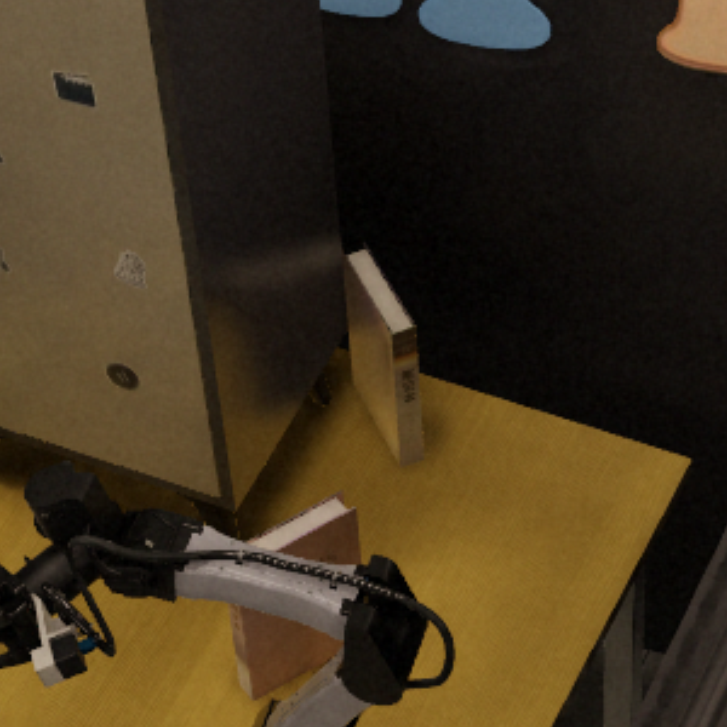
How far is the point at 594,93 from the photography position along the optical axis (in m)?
3.467

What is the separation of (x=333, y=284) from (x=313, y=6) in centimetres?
41.9

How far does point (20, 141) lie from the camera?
2.979m

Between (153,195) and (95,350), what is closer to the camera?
(153,195)

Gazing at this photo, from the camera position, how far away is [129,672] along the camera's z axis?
10.801ft

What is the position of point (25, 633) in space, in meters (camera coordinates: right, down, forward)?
(-0.333, 0.266, 2.825)

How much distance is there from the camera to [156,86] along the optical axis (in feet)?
9.259

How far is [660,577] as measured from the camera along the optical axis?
4.085 m

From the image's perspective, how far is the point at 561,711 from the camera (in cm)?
322.6

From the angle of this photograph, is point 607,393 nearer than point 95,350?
No

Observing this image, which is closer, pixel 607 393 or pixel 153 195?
pixel 153 195

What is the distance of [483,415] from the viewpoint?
3528mm

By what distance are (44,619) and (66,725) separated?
475 mm

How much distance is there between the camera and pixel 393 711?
3234 mm

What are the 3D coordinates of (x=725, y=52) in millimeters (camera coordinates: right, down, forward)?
(425, -365, 3358)

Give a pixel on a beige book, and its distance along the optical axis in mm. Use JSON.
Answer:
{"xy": [371, 333], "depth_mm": 3393}

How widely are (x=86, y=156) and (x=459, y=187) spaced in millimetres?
816

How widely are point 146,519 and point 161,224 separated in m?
0.329
